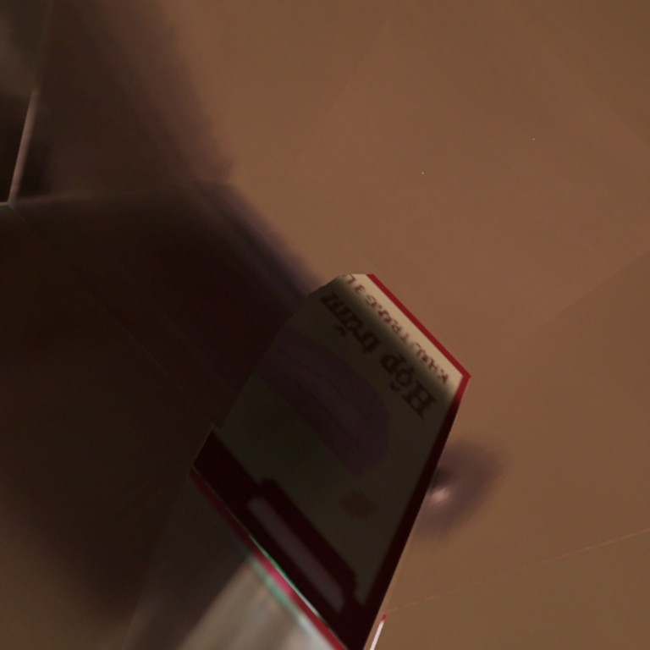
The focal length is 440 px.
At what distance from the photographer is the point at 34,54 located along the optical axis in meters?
0.13

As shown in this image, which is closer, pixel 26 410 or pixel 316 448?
pixel 26 410

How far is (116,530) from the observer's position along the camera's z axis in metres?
0.12

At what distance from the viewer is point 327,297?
266mm

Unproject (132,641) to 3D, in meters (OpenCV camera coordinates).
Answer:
(-0.050, 0.082, 0.113)

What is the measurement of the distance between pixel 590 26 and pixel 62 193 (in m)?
0.20

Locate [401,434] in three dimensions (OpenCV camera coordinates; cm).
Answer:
(3.9, 5.6, 22.2)

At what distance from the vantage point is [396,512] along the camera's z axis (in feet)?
0.62

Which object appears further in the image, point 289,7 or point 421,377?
point 421,377

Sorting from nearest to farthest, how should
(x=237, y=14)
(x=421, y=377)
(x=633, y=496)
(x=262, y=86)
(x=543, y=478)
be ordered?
(x=633, y=496), (x=543, y=478), (x=237, y=14), (x=262, y=86), (x=421, y=377)

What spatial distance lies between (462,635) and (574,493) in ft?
0.18

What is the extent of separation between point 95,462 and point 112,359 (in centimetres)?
3.8

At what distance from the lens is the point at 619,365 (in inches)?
6.86

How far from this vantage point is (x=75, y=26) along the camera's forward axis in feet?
0.44

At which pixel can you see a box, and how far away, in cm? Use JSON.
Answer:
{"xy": [344, 411], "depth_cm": 20.9}

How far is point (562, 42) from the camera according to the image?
0.623ft

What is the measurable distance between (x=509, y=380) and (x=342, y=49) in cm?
21.8

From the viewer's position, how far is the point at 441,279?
0.31 m
